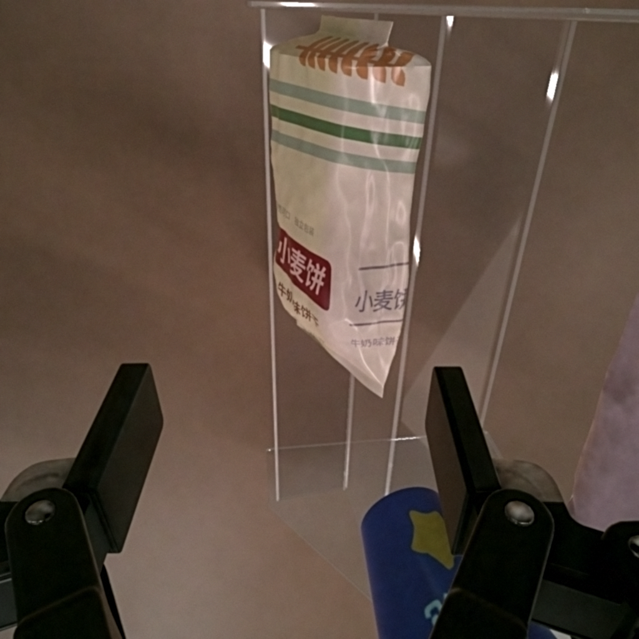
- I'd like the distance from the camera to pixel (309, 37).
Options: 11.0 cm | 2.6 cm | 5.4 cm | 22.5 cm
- 22.5 cm
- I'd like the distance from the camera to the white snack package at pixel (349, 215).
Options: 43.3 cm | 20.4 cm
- 20.4 cm
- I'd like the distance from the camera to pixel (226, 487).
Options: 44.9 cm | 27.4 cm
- 44.9 cm
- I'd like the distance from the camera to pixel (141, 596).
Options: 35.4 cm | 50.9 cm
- 50.9 cm
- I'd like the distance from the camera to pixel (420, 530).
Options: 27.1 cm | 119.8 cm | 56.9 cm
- 27.1 cm
